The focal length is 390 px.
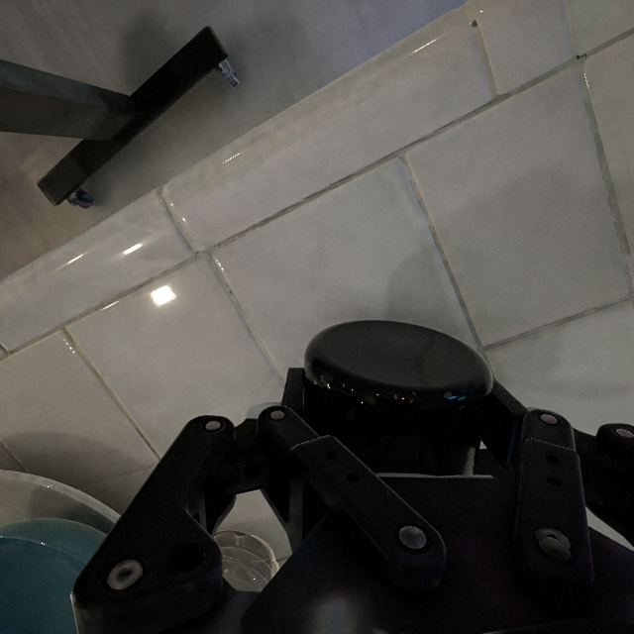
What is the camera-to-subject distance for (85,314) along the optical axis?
236 mm

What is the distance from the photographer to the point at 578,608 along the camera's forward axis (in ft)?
0.208

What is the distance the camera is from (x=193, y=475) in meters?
0.091

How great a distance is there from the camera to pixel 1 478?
0.883 feet

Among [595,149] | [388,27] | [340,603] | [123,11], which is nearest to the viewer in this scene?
[340,603]

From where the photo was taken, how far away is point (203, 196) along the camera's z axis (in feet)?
0.643

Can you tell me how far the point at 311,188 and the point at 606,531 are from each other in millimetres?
273

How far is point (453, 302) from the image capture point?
201mm

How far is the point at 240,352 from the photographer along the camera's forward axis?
0.230 meters

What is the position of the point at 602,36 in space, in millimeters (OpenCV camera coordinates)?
(113, -111, 153)

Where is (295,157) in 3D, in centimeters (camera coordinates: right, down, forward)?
(-1.0, -7.6, 18.3)

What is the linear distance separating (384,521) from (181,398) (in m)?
0.202

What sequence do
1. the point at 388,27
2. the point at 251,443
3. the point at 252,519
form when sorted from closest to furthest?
the point at 251,443, the point at 252,519, the point at 388,27

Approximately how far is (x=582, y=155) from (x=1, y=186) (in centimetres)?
153.1

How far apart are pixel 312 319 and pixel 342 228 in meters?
0.053

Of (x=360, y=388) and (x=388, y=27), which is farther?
(x=388, y=27)

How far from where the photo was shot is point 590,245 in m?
0.182

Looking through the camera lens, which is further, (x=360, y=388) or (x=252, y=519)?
(x=252, y=519)

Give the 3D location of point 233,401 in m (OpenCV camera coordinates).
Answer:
(-0.053, 0.053, 0.243)

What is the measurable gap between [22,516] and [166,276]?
0.243 metres

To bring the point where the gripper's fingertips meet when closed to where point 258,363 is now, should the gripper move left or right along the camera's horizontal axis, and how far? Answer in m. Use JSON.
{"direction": "left", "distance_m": 0.064}

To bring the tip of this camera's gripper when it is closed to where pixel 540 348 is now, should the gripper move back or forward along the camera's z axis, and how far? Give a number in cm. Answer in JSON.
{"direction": "forward", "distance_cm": 3.2}

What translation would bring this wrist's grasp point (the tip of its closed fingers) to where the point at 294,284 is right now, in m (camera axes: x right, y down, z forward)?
(-0.041, -0.047, 0.038)

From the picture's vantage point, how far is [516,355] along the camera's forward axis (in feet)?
0.679

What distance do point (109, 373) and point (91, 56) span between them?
3.800 ft

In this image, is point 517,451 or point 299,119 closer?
point 517,451

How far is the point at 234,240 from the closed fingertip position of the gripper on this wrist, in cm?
10.7
